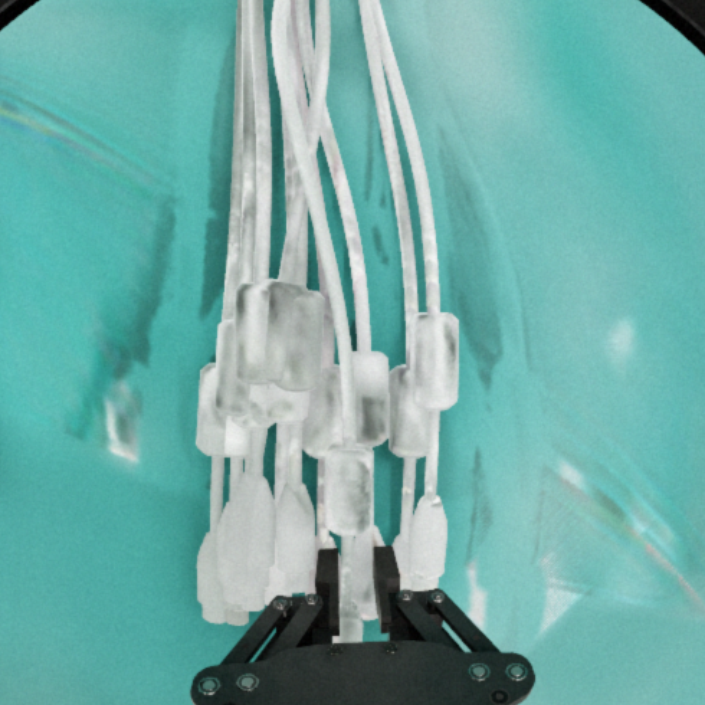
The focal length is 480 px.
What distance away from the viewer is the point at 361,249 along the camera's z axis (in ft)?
0.53

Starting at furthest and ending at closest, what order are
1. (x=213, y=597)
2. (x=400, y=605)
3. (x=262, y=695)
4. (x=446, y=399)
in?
1. (x=213, y=597)
2. (x=446, y=399)
3. (x=400, y=605)
4. (x=262, y=695)

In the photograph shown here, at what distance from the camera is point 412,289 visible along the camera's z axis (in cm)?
16.5

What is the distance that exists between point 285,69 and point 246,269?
0.216 feet

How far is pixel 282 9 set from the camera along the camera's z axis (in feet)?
0.40

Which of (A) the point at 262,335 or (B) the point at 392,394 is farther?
(B) the point at 392,394

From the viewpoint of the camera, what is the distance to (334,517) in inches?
6.19

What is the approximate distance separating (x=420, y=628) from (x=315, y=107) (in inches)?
6.41

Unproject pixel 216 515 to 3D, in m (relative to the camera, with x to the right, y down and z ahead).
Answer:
(-0.052, 0.063, 0.172)

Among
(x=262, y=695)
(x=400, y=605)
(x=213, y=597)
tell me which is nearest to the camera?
(x=262, y=695)

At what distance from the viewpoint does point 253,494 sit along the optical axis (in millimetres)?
164

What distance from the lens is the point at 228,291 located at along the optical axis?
159mm

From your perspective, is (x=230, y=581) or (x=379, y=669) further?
(x=230, y=581)

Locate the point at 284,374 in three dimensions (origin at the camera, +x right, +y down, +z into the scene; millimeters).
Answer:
(-22, 7, 151)

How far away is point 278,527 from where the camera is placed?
0.17 meters

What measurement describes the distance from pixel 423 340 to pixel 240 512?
0.09 meters

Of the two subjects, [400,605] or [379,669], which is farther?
[400,605]

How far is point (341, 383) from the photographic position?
0.515 ft

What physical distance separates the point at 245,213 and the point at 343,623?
6.31 inches

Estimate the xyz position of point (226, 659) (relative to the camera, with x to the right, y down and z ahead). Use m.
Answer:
(-0.034, 0.086, 0.111)

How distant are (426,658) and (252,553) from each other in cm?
8.5

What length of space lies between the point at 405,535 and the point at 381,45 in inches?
7.14

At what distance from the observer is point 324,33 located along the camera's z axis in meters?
0.13
